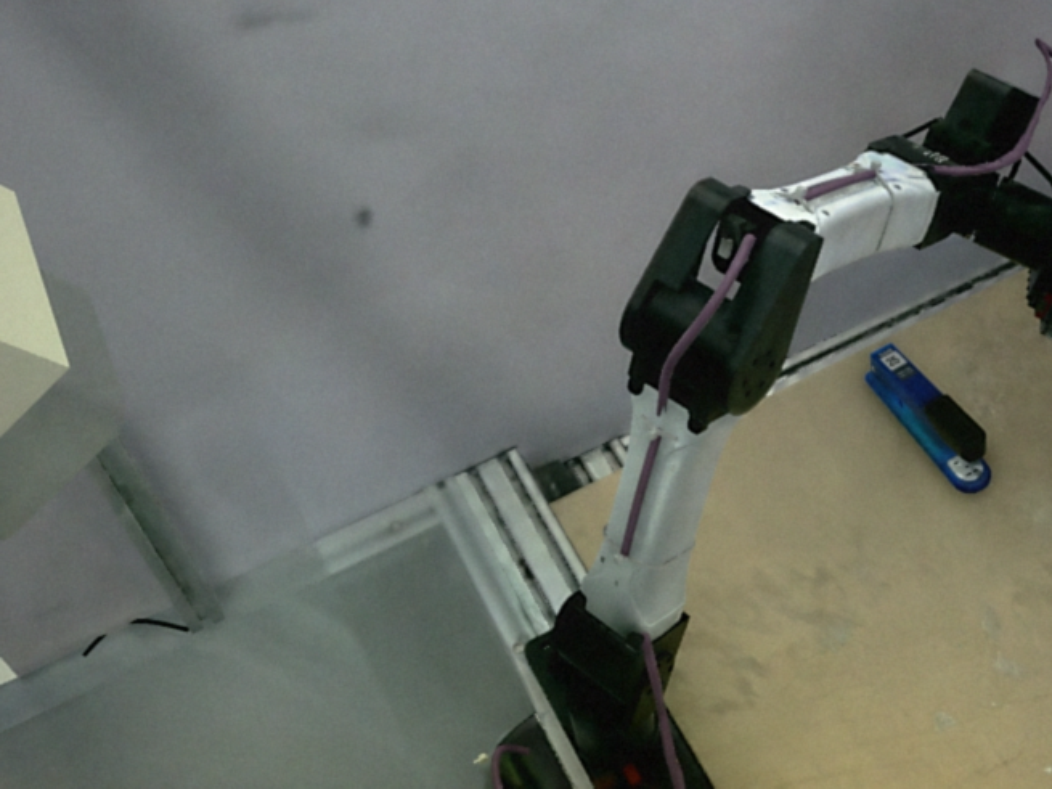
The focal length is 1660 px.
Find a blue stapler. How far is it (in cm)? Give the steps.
Position in the image: (953, 453)
Endpoints: (877, 350), (990, 483)
Span in pixels = sqrt((990 - 877)**2 + (483 - 350)**2) = 175 px
Actual span ~ 15.2 cm
Distance from the camera = focal length * actual span / span in pixels = 1660 * 15.2 / 175 = 144.2 cm
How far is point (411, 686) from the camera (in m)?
1.34
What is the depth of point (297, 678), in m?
1.36
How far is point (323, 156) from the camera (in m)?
1.14
